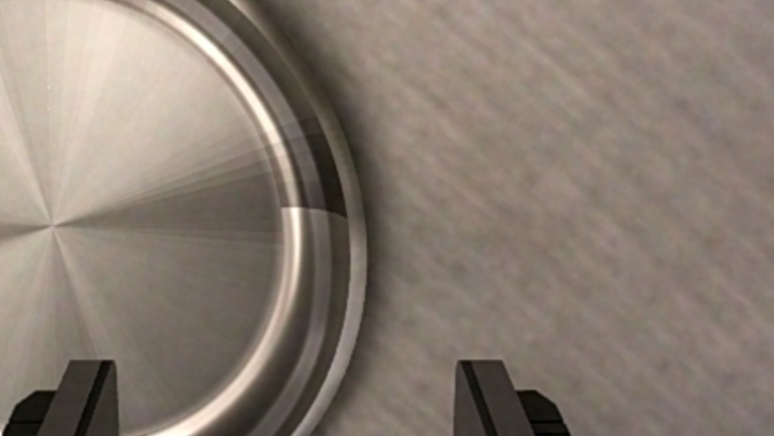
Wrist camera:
In the gripper's frame, where vertically is point (581, 84) compared with the gripper's line of pointing?
Should be 4.2 cm up.
Could you work out how far sideways the hand has to go to line up with point (581, 84)?
My estimate is 5.8 cm to the right.
What forward advance puts the fingertips level with point (581, 84)?
Looks like 6.0 cm.
